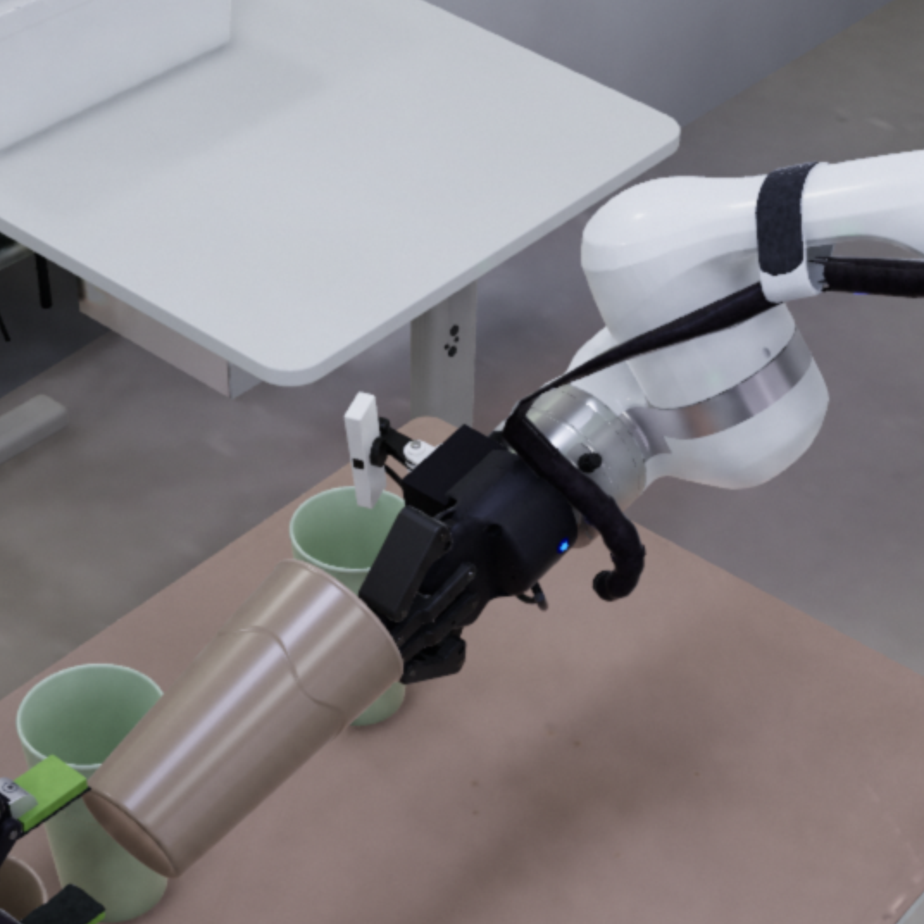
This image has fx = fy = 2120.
How wide does the brown cup @ (305, 642) measure? In cm, please. Digits only. Answer: 7.7
How long is it, the brown cup @ (305, 642)? In cm, please. Digits only. Answer: 17.3
What is the depth value of the brown cup @ (305, 642)? In cm, please. Digits only. Answer: 108.1
